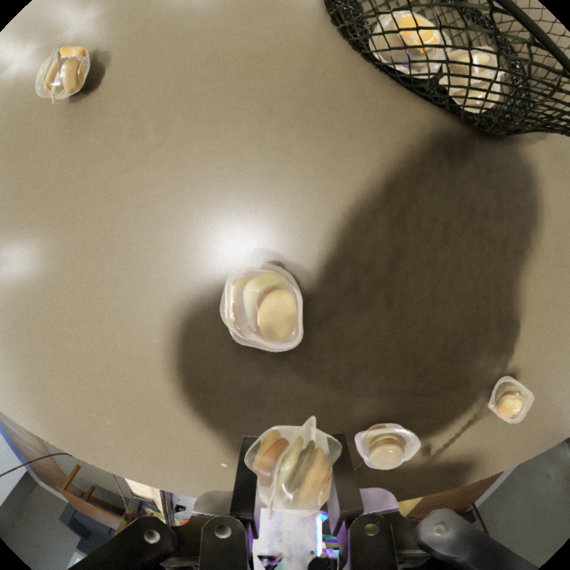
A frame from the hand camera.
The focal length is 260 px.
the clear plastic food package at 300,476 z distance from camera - 6 cm
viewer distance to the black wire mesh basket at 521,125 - 7 cm
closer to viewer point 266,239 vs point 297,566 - point 266,239
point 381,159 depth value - 12 cm
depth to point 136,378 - 16 cm
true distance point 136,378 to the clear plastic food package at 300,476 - 15 cm
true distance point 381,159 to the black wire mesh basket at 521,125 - 8 cm
